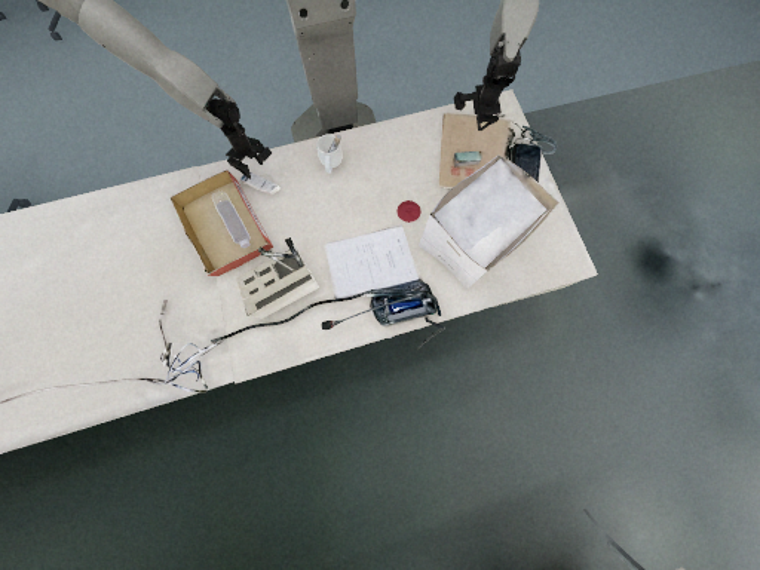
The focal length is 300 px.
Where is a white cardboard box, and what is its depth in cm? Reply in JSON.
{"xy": [471, 269], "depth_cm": 90.1}
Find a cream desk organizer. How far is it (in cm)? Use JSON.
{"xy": [290, 285], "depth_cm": 104.3}
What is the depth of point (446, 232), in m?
0.86
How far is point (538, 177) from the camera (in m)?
1.12
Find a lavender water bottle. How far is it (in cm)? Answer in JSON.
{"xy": [235, 223], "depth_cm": 103.6}
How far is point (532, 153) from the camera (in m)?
1.14
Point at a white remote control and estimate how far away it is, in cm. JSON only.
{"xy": [259, 181], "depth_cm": 111.9}
